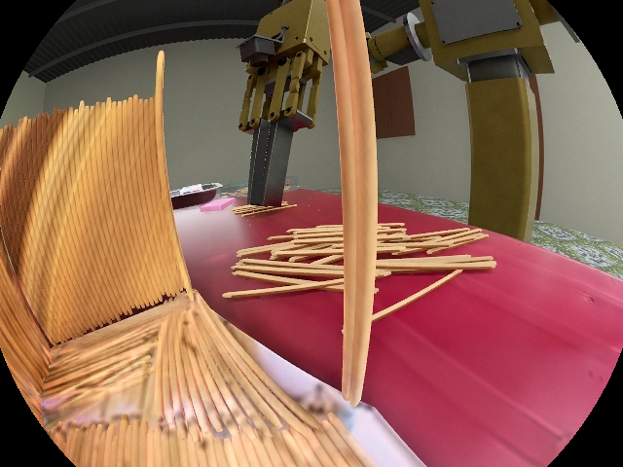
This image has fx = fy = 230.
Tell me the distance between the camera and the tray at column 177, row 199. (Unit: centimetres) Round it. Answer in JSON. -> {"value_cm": 27}
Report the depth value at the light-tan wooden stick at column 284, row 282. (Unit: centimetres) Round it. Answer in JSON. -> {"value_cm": 8}
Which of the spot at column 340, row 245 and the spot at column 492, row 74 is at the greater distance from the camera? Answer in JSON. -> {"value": "spot at column 492, row 74"}
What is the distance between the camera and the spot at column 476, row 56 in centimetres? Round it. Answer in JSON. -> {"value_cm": 31}
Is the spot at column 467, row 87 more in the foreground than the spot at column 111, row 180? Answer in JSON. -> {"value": false}
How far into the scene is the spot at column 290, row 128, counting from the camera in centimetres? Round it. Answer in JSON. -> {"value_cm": 19}
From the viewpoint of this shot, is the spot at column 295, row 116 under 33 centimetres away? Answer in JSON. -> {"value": true}
